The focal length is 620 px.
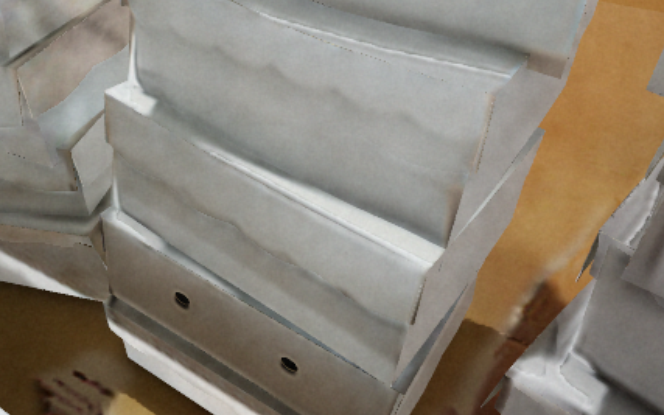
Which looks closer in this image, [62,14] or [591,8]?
[591,8]

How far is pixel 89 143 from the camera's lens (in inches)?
14.64

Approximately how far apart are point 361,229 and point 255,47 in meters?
0.089

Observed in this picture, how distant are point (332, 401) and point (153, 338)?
12.7 cm

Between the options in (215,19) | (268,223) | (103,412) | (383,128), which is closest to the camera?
(383,128)

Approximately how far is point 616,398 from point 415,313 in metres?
0.087

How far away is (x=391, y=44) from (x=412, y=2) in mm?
19

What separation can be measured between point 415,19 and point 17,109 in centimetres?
20.7

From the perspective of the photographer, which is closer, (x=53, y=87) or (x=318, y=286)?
(x=318, y=286)

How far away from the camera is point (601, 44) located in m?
0.773

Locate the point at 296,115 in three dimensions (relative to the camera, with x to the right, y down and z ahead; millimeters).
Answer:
(-16, -40, 268)

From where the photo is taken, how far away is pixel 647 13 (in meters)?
0.833

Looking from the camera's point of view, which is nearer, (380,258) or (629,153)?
(380,258)

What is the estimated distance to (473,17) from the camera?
0.232m

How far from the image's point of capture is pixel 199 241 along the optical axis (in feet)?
1.087

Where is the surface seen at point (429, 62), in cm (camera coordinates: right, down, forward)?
(3.6, -5.3, 22.8)

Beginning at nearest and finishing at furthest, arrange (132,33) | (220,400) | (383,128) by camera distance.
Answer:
(383,128) → (132,33) → (220,400)

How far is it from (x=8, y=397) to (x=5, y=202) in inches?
5.22

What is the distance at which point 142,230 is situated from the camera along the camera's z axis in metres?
0.356

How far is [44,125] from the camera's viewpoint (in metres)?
0.335

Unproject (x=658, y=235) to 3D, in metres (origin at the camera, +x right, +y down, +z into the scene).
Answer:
(0.105, 0.009, 0.208)

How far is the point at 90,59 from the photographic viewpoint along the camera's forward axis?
0.359 metres

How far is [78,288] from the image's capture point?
459mm
